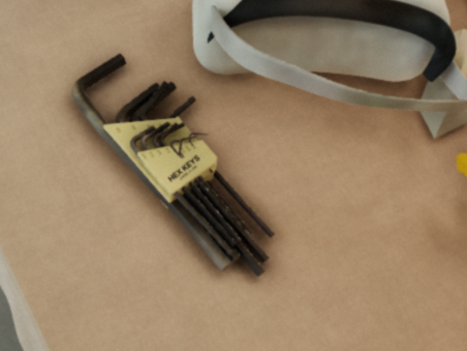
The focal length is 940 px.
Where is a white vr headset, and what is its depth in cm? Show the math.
Pixel: (380, 36)
Edges: (193, 45), (456, 45)
Size in pixels = 456 - 193 = 263 px
Physical size ≈ 18.7 cm
Distance from the camera = focal length * physical size / size in pixels = 940 * 18.7 / 263 = 66.8 cm
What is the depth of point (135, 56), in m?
0.72
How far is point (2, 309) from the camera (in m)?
1.41
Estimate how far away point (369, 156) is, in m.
0.69
